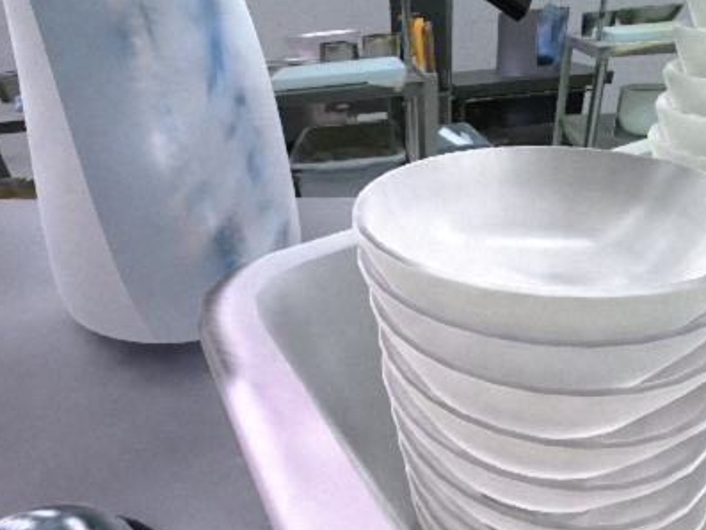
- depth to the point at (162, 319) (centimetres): 24.0
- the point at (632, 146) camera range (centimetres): 20.2
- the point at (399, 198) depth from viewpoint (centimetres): 11.3
